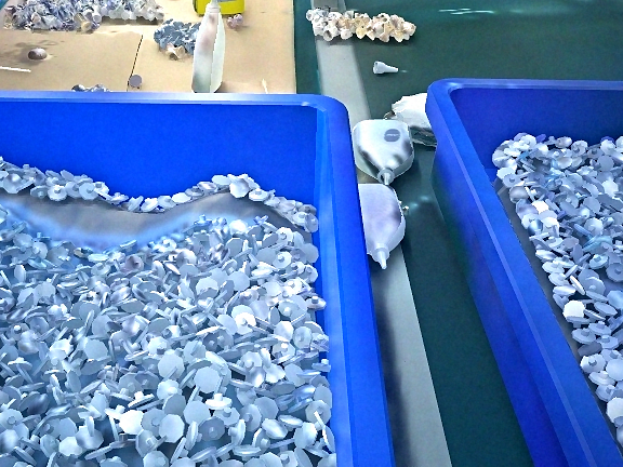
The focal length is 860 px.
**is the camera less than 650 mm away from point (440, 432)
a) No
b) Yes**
b

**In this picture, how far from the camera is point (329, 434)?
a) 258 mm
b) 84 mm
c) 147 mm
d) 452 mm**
d

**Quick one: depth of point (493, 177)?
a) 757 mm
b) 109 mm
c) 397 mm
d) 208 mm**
a

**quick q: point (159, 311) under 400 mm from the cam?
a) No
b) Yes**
a

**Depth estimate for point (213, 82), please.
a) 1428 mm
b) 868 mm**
b

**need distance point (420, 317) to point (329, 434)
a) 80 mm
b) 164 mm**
b

